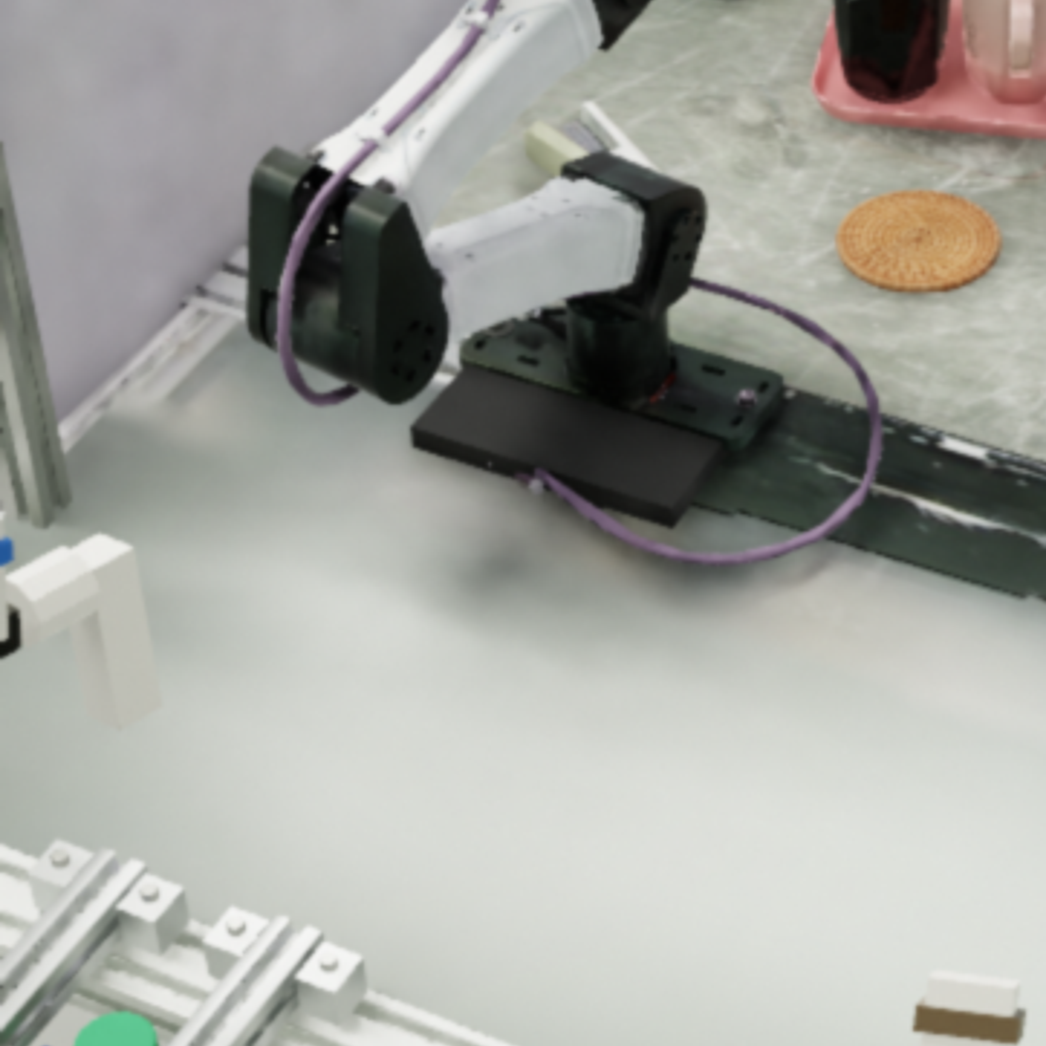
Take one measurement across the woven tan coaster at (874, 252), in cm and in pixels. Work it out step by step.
Actual size ≈ 11.0 cm
Opposite edges: (835, 241), (1002, 241)
Size in the image = 1002 - 835 = 167 px
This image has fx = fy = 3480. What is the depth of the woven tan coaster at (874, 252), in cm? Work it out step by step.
Depth = focal length * actual size / size in the image = 3480 * 11.0 / 167 = 229.2 cm
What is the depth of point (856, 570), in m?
2.058
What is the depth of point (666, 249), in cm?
208.7
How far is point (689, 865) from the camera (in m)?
1.887
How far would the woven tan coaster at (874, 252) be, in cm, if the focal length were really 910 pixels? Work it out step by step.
Depth = focal length * actual size / size in the image = 910 * 11.0 / 167 = 59.9 cm
